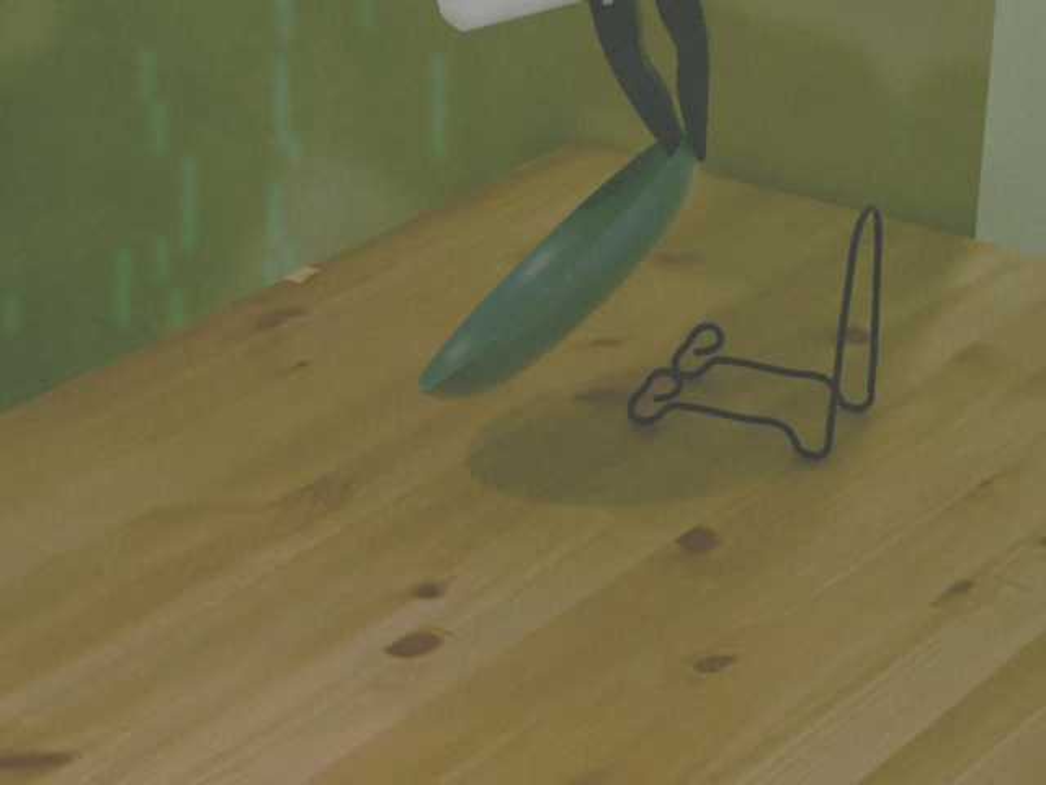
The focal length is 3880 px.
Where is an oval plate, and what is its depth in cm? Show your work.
Position in the image: (482, 355)
Edges: (444, 400), (692, 152)
Size in pixels = sqrt((692 - 444)^2 + (400 - 152)^2) = 351 px
True size: about 17.7 cm
Depth = focal length * true size / size in pixels = 3880 * 17.7 / 351 = 195.7 cm
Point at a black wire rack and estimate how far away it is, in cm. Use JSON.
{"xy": [631, 404], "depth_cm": 211.5}
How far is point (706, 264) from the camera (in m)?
2.353
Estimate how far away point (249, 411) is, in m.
2.116
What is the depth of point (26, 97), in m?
2.796
